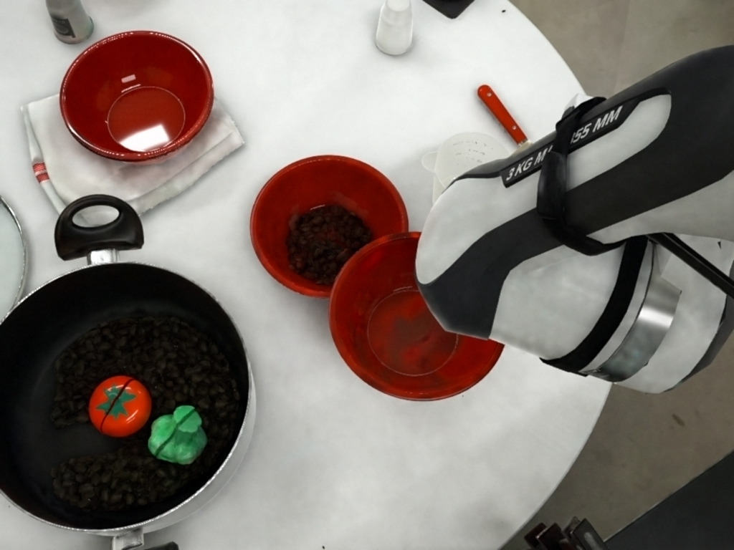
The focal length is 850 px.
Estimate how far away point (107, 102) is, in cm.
96.0
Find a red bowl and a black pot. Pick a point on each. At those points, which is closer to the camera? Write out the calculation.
Red bowl: at (304, 185), depth ≈ 91.7 cm
Black pot: at (58, 308), depth ≈ 82.4 cm
Compare the depths: 82.4 < 91.7
Closer to the camera: black pot
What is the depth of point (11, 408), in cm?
81.8
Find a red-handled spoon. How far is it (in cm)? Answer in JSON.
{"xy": [495, 107], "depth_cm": 98.2}
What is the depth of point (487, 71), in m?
1.019
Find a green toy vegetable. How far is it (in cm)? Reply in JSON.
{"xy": [191, 442], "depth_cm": 79.7}
